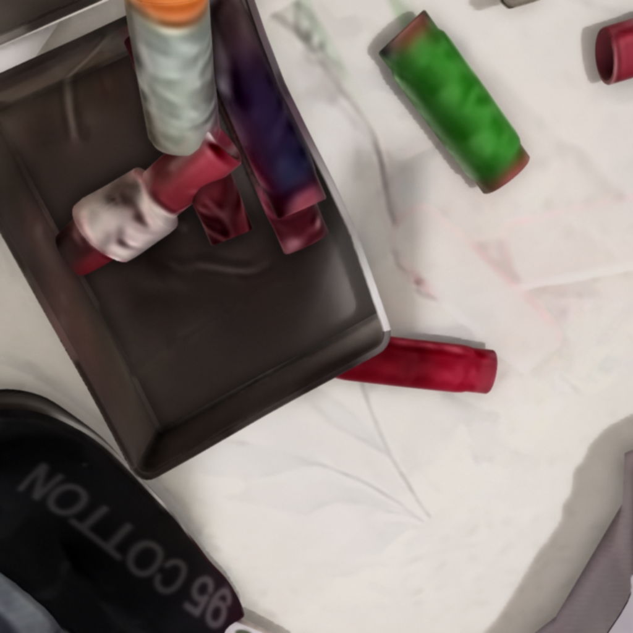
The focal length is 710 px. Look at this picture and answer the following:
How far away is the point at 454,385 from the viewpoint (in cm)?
21.9

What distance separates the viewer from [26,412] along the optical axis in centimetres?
21.6

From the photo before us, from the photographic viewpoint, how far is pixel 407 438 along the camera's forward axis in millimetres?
243

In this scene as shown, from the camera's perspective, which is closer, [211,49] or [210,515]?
[211,49]

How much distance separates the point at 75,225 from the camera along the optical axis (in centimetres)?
18.3

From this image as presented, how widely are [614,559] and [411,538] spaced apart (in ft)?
0.226

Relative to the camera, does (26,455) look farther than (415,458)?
No

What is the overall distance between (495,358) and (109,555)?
0.145 meters

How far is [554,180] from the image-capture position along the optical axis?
0.208 m

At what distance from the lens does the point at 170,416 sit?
0.198m

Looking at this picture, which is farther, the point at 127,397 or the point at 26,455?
the point at 26,455

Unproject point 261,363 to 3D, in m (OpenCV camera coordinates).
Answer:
(-0.015, 0.013, 0.196)

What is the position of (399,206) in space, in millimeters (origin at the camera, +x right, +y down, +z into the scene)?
(25, -33, 211)

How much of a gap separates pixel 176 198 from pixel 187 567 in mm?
139

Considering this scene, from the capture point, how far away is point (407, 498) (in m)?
0.253

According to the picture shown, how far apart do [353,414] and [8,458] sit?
11.1 centimetres

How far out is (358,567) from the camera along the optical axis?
266 mm
